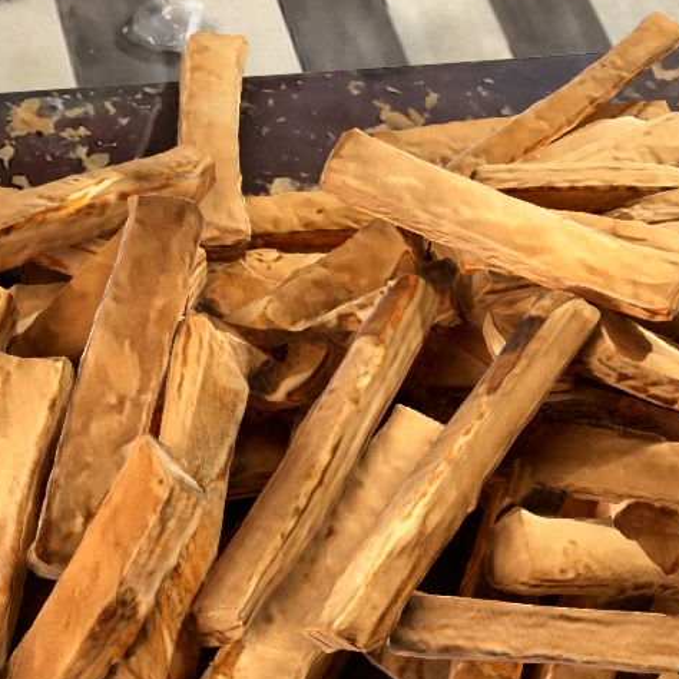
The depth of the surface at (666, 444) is 70.8 cm.
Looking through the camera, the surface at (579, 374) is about 75.9 cm away.
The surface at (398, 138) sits 89.6 cm from the camera.
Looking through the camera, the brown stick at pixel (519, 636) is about 65.0 cm away.
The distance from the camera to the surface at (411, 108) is 93.8 cm.
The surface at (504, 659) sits 65.1 cm from the camera.
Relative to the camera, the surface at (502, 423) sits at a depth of 66.4 cm.
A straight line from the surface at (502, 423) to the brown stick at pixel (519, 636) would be 9.0 cm long.
